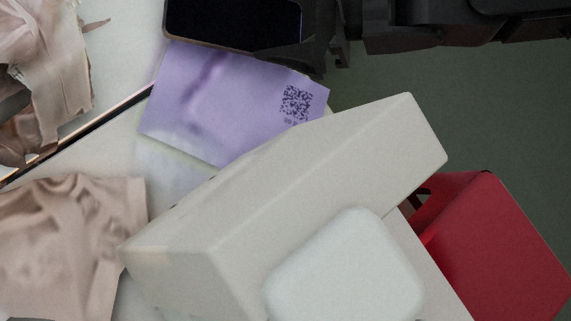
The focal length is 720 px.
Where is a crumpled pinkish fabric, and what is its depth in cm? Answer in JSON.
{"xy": [31, 12], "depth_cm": 68.3}
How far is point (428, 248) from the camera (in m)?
1.255
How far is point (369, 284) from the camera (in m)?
0.535
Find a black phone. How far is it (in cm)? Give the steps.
Location: (203, 14)
Opposite edges: (163, 3), (300, 33)
Apparent size = √((300 - 163)² + (33 - 3)²) = 140 px
Physical size ≈ 16.5 cm
Depth = focal length · physical size / apparent size = 720 · 16.5 / 140 = 84.9 cm
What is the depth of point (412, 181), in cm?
59.4
